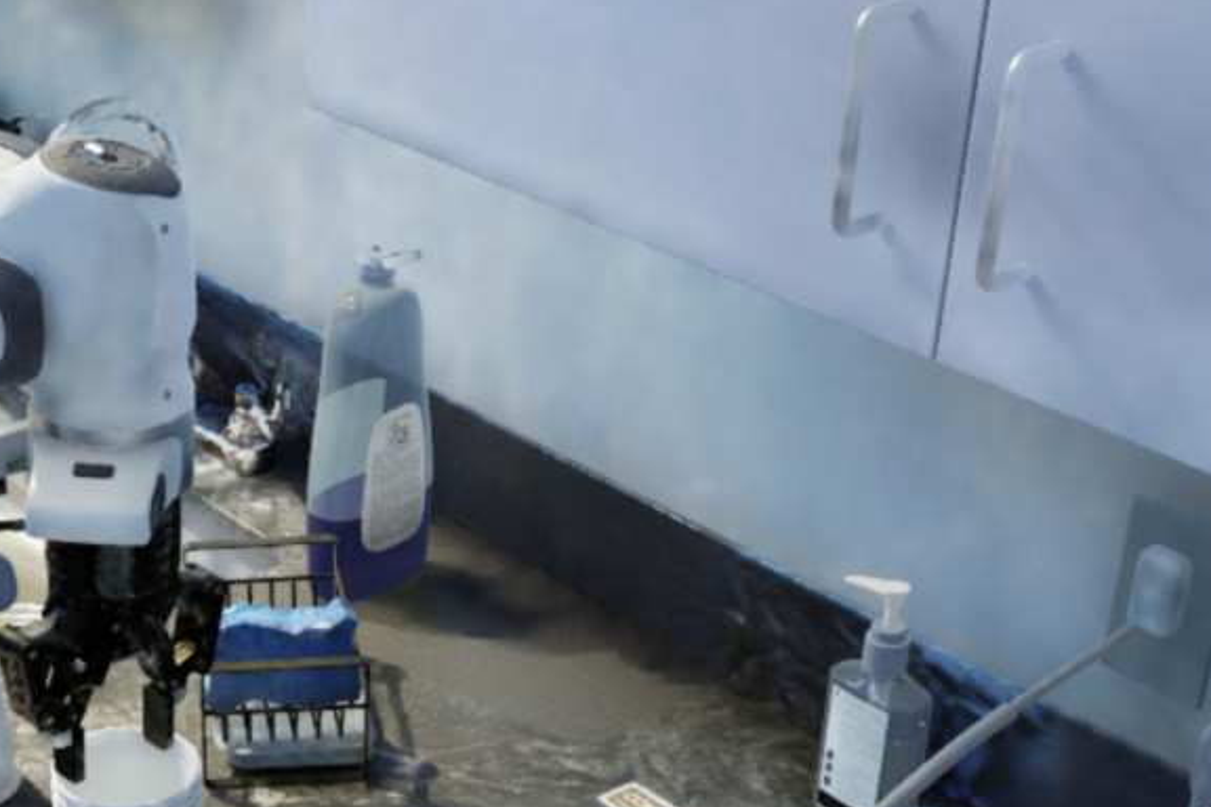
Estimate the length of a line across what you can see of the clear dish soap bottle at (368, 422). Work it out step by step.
Physical size ≈ 24.1 cm
Edges: (368, 282), (368, 598)
Apparent size = 598 − 282 = 316 px
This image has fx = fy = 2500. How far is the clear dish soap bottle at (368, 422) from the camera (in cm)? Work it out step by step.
Distance from the camera = focal length × physical size ÷ apparent size = 2500 × 24.1 ÷ 316 = 190.7 cm
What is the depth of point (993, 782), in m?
1.606
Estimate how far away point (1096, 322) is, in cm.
103.9
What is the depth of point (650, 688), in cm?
176.9
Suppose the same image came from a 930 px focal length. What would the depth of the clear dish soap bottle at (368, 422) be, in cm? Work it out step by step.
Distance from the camera = focal length × physical size ÷ apparent size = 930 × 24.1 ÷ 316 = 70.9 cm
